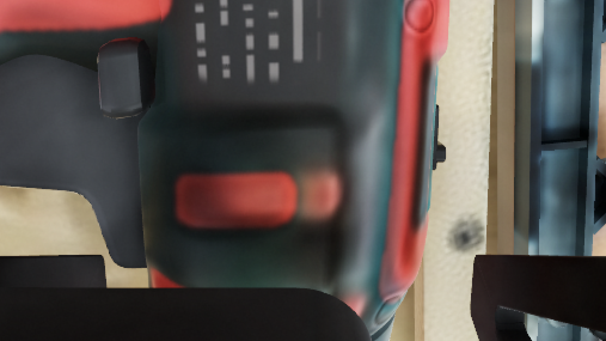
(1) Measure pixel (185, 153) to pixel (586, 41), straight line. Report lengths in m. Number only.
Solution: 0.092
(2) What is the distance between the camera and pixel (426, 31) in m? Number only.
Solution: 0.095
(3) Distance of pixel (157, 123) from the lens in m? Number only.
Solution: 0.099
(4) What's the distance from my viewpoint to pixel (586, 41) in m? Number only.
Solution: 0.122
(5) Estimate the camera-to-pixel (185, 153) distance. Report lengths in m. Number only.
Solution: 0.094
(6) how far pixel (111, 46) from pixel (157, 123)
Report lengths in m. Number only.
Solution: 0.015
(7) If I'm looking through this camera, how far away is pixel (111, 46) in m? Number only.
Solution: 0.095
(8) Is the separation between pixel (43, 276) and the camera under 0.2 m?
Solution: Yes
